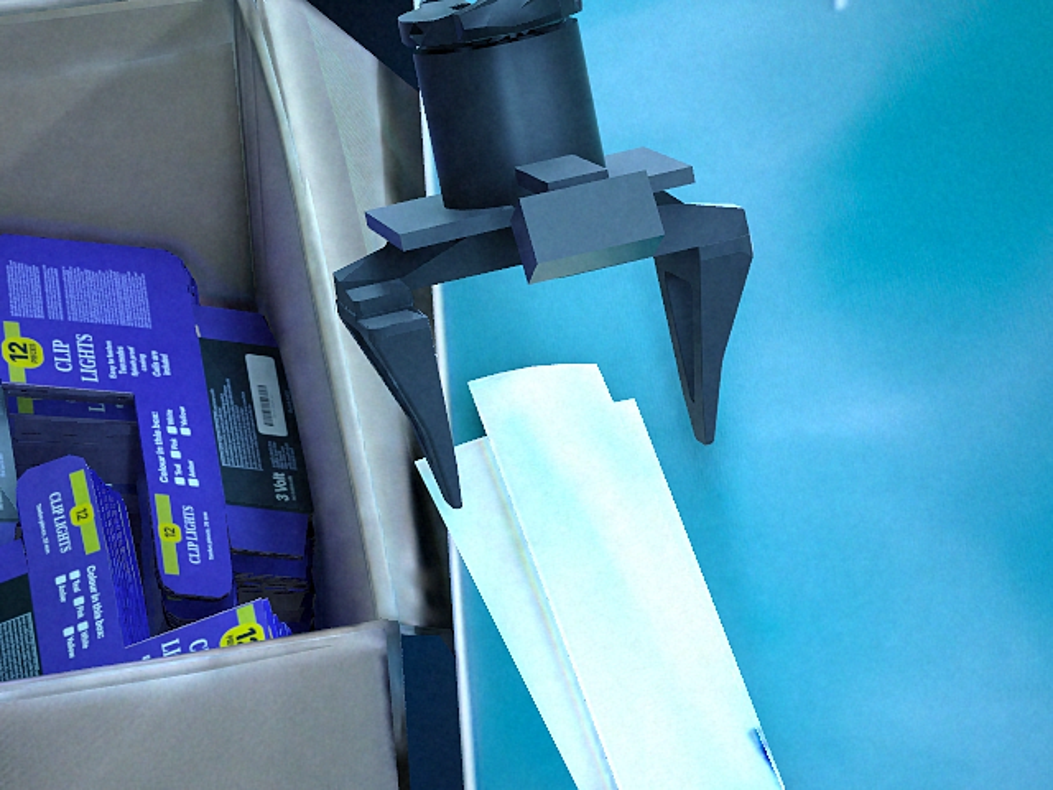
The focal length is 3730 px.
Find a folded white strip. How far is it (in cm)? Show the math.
Location: (670, 713)
Opposite edges: (500, 634), (695, 558)
Size in pixels = √((695 − 500)² + (634 − 558)²) = 209 px
Physical size ≈ 7.4 cm
Distance from the camera = focal length × physical size ÷ size in pixels = 3730 × 7.4 ÷ 209 = 132.1 cm
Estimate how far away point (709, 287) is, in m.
1.264
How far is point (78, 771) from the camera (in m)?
1.375
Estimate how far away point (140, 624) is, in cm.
154.3
